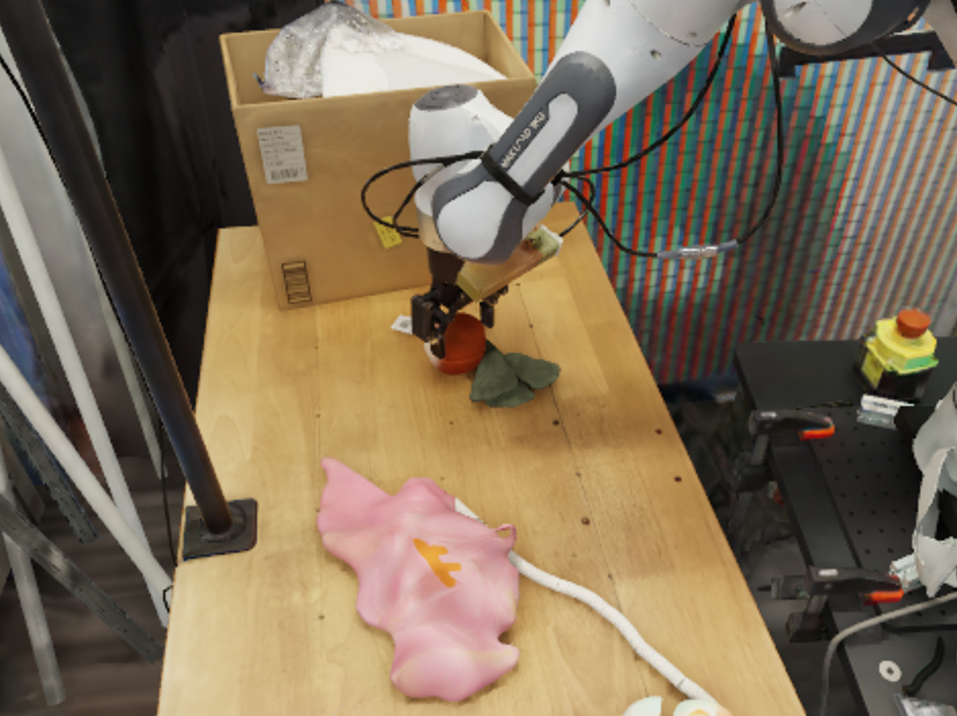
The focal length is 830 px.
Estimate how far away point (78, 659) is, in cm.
171.8
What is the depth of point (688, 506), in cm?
97.9
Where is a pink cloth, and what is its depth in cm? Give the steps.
Location: (403, 545)
Opposite edges: (357, 579), (518, 575)
Apparent size = sqrt((518 - 357)^2 + (579 - 575)^2) = 161 px
True size: about 16.5 cm
Distance from the camera = focal length * true size / apparent size = 830 * 16.5 / 161 = 85.1 cm
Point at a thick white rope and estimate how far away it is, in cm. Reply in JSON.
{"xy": [639, 647], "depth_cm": 82.6}
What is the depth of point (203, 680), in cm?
79.6
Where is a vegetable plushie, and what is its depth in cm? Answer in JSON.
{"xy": [468, 339], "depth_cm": 108.7}
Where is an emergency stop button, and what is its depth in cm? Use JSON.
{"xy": [904, 337], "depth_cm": 106.0}
